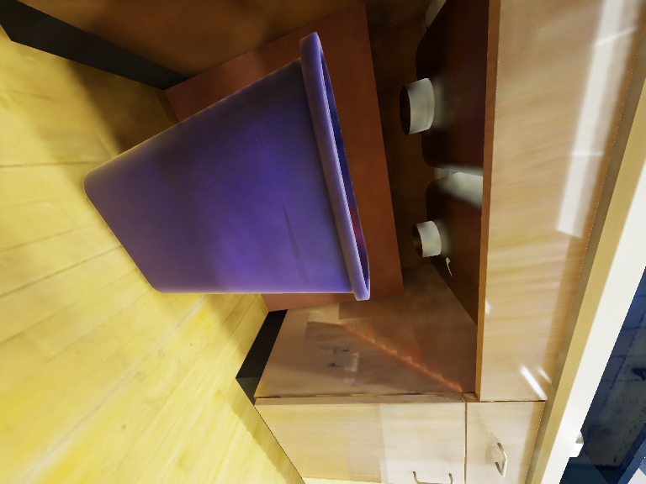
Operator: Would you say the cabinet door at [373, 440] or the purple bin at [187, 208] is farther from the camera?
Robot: cabinet door
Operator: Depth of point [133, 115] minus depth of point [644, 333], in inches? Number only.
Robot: -10.5
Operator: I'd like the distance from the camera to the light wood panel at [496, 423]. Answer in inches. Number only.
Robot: 18.9
